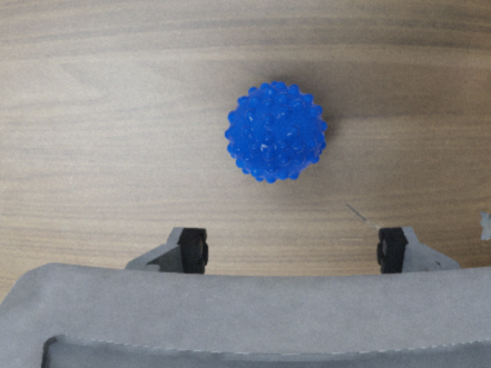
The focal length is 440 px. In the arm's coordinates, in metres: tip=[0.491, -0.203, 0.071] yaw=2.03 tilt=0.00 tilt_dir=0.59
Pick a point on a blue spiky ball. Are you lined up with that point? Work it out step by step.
Blue spiky ball: pixel (280, 126)
Going straight down, the gripper lands at: (292, 177)
Offset right in the image ≈ -0.007 m
Offset up in the image ≈ 0.036 m
Image right, in the arm's axes = (cos(yaw), sin(yaw)) = (cos(2.03), sin(2.03)) = (-0.443, 0.896)
Image up, in the arm's axes = (-sin(yaw), cos(yaw)) = (-0.896, -0.443)
Move = offset right × image right + offset up × image up = -0.007 × (-0.443, 0.896) + 0.036 × (-0.896, -0.443) = (-0.029, -0.022) m
New position = tip + move = (0.491, -0.203) + (-0.029, -0.022) = (0.462, -0.225) m
Length of the move = √((-0.029)² + (-0.022)²) = 0.036 m
Lined up (within 0.02 m)? 0.036 ≥ 0.02, so no
